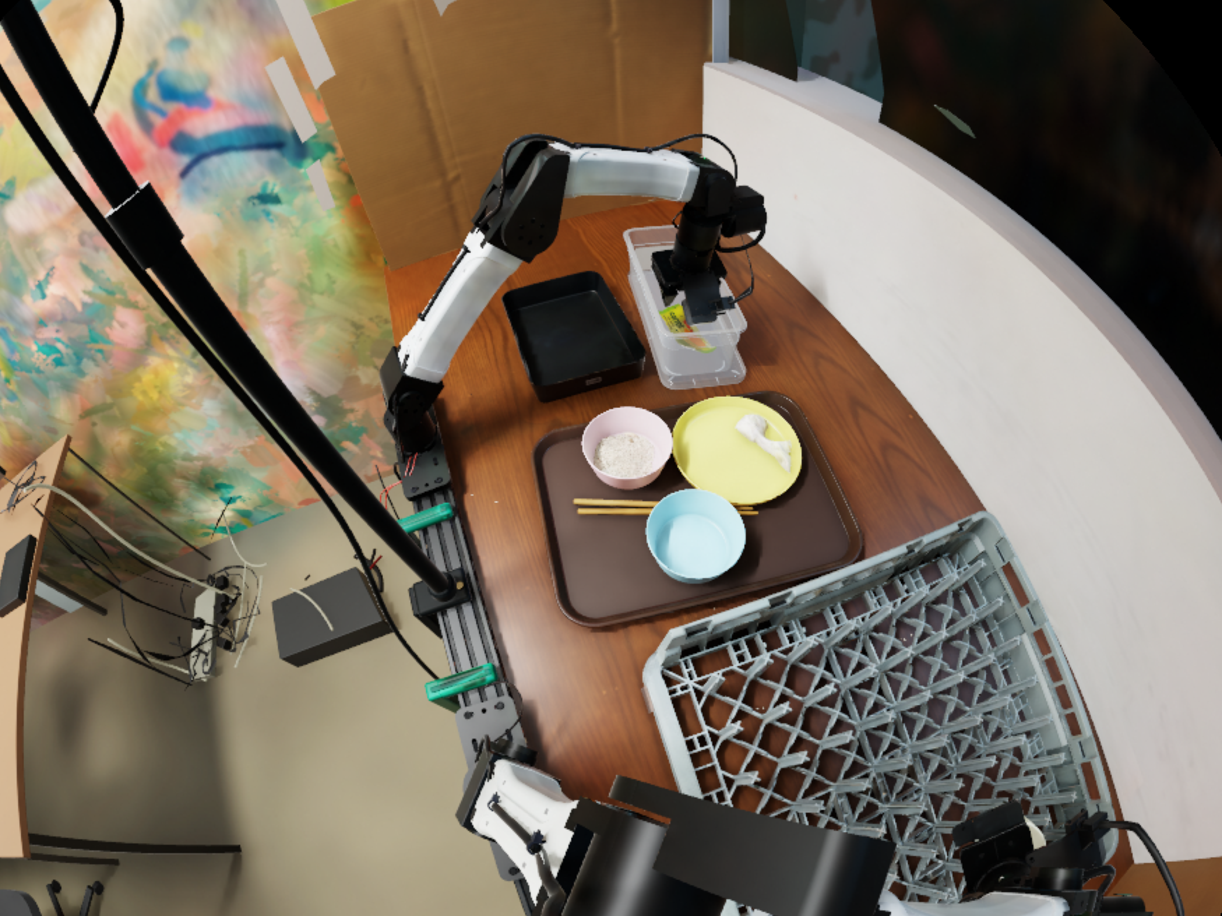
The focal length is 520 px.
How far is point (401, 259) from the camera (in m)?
1.027
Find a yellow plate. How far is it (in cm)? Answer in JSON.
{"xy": [710, 469], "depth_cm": 69.4}
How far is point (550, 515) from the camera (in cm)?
69.1
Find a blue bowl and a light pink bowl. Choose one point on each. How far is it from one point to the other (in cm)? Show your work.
Blue bowl: at (698, 527), depth ≈ 65.7 cm
Light pink bowl: at (602, 427), depth ≈ 71.8 cm
Difference across the image ≈ 18.3 cm
Depth difference = 71.8 − 65.7 = 6.1 cm
Distance = √(difference across the image² + depth difference²) = √(18.3² + 6.1²) = 19.3 cm
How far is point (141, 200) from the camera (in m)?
0.163
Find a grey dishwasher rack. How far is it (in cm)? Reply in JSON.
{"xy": [1006, 624], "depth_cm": 51.6}
